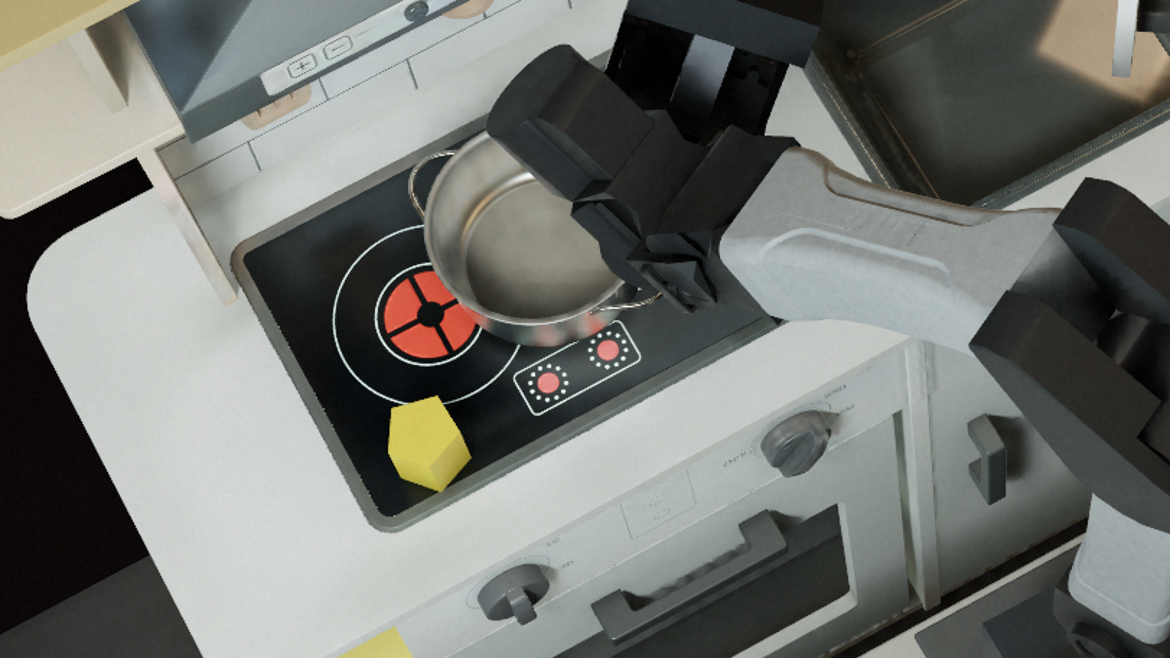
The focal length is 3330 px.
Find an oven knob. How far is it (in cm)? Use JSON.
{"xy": [794, 433], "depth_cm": 185.2}
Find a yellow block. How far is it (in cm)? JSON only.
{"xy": [419, 443], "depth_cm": 177.1}
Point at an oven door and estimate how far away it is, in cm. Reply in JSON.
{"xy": [701, 651], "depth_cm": 218.0}
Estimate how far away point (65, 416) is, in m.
2.438
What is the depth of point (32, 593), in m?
2.396
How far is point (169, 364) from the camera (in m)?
1.844
